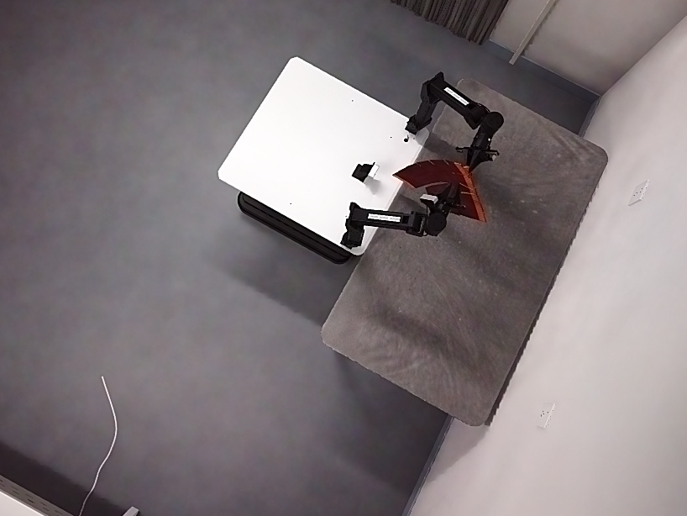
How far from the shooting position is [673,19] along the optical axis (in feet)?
9.196

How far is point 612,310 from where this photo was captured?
1948 millimetres

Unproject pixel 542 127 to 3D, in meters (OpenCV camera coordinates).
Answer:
(0.911, -0.599, 2.792)

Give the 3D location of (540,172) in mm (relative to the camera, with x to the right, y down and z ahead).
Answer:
(888, -384, 2749)

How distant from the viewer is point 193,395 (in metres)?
3.212

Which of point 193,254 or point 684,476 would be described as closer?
point 684,476

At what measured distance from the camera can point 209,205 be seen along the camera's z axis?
340.7 centimetres

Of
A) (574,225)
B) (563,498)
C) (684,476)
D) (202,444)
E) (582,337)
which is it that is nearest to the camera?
(684,476)

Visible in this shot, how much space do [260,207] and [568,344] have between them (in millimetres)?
1745

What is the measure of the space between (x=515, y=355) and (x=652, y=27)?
172.8 centimetres

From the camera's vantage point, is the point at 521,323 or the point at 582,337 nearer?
the point at 582,337

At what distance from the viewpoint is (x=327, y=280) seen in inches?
132.50

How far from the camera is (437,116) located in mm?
3586

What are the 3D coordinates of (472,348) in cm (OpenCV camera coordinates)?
(54.1, 37.9, 258.0)

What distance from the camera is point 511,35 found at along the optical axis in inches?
136.35

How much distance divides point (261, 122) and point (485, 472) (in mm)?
1709

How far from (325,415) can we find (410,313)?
94.4 cm

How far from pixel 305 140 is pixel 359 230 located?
666mm

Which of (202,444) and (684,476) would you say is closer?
(684,476)

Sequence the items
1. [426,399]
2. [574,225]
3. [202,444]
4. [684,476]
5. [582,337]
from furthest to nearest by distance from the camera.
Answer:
1. [202,444]
2. [574,225]
3. [426,399]
4. [582,337]
5. [684,476]

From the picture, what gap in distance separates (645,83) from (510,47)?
0.944 meters

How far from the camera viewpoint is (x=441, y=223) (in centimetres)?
201.2

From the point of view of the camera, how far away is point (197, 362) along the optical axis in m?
3.244
